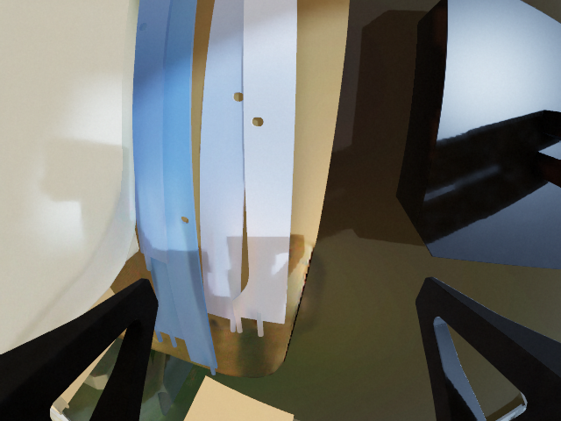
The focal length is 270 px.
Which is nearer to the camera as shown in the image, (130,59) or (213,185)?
(130,59)

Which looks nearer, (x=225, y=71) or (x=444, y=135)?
(x=225, y=71)

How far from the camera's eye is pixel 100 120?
10.3cm

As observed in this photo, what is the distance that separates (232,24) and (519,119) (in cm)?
57.6

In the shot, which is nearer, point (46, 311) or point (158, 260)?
point (46, 311)

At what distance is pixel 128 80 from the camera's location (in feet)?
0.39

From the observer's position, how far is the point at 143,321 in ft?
0.26

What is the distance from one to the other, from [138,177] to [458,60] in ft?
1.76

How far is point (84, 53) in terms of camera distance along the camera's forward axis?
0.263 feet

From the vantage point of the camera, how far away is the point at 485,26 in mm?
323

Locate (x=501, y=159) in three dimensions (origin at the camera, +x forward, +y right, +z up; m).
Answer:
(0.412, 0.452, 0.105)

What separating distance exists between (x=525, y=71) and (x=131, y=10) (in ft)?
2.12

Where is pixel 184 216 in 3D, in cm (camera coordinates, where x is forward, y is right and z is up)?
(16.8, -6.3, -0.4)

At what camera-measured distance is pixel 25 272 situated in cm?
7.2

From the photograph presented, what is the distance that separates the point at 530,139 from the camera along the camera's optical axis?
378mm

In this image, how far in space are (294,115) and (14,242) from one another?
0.461ft

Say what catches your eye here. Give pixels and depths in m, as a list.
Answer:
- blue strip (201, 345): 0.219 m

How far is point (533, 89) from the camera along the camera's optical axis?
13.33 inches
